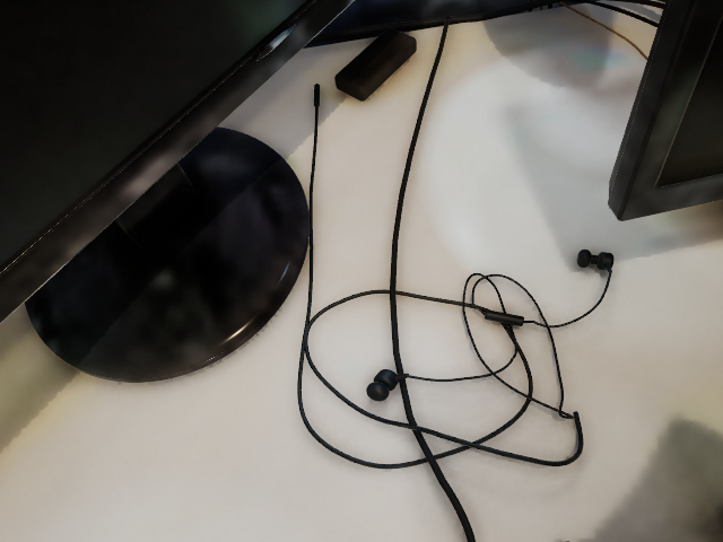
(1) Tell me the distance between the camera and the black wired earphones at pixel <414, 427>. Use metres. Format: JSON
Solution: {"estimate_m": 0.311}
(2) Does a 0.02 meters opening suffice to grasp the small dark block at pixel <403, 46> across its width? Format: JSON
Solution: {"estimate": false}
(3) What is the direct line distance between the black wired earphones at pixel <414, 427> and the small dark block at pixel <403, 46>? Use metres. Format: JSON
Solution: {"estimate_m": 0.328}
